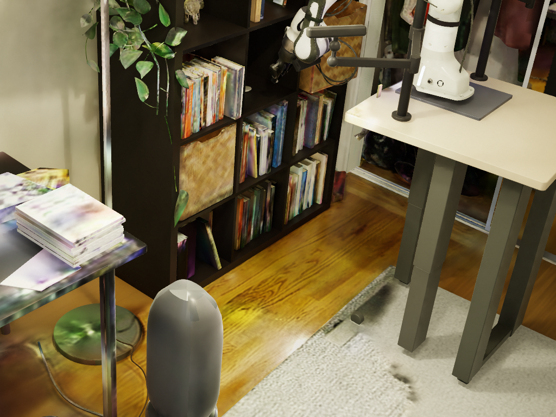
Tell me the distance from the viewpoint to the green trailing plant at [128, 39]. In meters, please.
2.78
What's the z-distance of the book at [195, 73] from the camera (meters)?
3.01
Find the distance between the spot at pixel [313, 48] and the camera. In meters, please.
2.98
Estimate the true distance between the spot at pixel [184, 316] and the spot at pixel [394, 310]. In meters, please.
1.44
